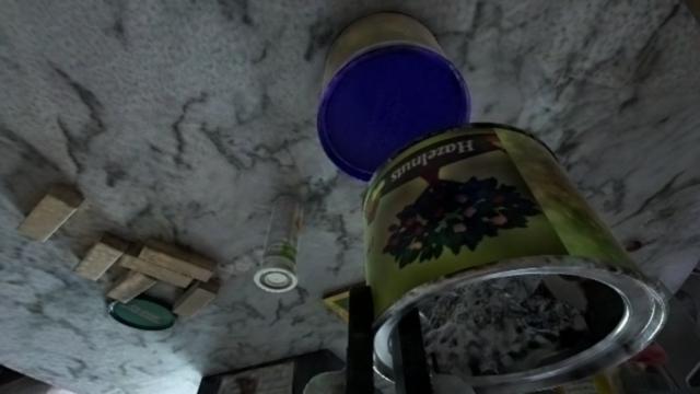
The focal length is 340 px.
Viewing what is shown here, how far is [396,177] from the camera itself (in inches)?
4.79

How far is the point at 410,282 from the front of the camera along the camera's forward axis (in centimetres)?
8.9

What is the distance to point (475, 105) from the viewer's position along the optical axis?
0.260 metres

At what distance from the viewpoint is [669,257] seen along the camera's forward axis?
391 millimetres

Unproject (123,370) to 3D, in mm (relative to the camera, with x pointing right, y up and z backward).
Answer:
(-398, -304, -590)

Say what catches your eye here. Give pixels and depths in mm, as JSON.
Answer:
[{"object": "wooden block", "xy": [200, 296], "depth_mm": 407}, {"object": "small white container", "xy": [292, 211], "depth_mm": 305}, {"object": "can", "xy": [401, 26], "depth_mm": 191}]

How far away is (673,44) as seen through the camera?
0.231 meters

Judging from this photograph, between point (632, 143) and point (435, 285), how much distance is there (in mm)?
306

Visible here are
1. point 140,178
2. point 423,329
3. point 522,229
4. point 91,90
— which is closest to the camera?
point 522,229

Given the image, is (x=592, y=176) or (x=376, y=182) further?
(x=592, y=176)

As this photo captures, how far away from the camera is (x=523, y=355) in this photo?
13.1 cm

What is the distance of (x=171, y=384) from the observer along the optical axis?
0.636m

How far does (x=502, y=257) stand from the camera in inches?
3.13

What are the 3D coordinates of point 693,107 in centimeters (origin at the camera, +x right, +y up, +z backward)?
(27.0, 7.0, -26.4)

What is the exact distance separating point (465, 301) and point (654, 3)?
23.9 cm

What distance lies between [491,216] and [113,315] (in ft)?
1.743

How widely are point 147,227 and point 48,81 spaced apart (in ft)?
0.508

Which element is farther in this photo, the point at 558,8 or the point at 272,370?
the point at 272,370
